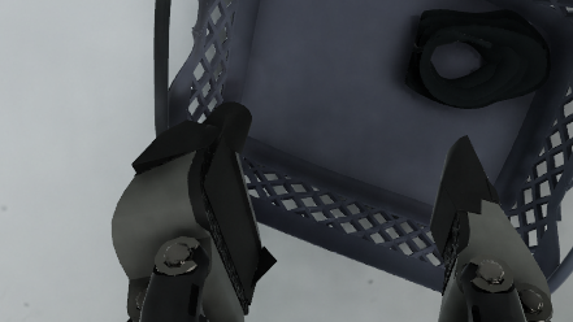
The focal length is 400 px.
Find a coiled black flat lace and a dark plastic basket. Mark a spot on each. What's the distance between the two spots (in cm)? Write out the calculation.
Coiled black flat lace: pixel (516, 51), depth ≈ 20.4 cm
Dark plastic basket: pixel (309, 113), depth ≈ 23.6 cm
Offset in the image plane ≈ 11.0 cm
Depth offset = 23.6 − 20.4 = 3.2 cm
Straight-line distance = √(offset in the image plane² + depth offset²) = √(11.0² + 3.2²) = 11.5 cm
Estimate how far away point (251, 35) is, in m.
0.221
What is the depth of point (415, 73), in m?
0.214
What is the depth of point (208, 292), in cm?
8.3
